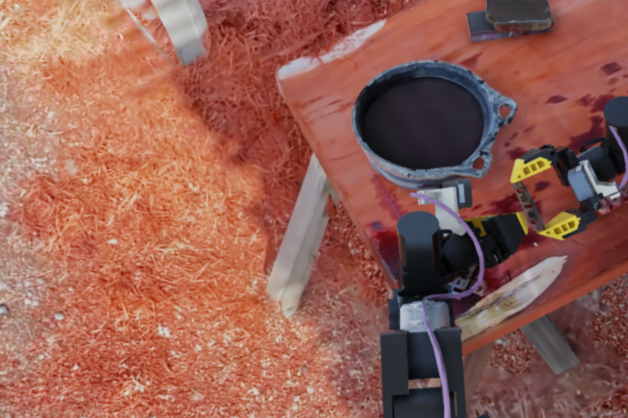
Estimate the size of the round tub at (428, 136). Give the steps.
Real size ≈ 23.2 cm
Edge pixels: (398, 185), (455, 64)
Apparent size = sqrt((455 - 398)^2 + (185 - 64)^2) = 134 px
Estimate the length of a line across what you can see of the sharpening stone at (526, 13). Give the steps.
Real size ≈ 11.6 cm
Edge pixels: (485, 13), (550, 13)
Apparent size = 550 - 485 = 65 px
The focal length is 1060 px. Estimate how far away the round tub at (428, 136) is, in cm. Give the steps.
Distance = focal length * real size / apparent size = 1060 * 23.2 / 134 = 183.5 cm
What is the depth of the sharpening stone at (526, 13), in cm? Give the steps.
Distance = focal length * real size / apparent size = 1060 * 11.6 / 65 = 189.2 cm
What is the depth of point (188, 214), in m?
2.627
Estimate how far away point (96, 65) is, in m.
2.891
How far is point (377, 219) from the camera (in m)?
1.747
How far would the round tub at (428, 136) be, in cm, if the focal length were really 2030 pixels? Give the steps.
Distance = focal length * real size / apparent size = 2030 * 23.2 / 134 = 351.5 cm
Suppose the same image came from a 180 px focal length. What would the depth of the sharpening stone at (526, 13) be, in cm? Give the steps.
Distance = focal length * real size / apparent size = 180 * 11.6 / 65 = 32.1 cm
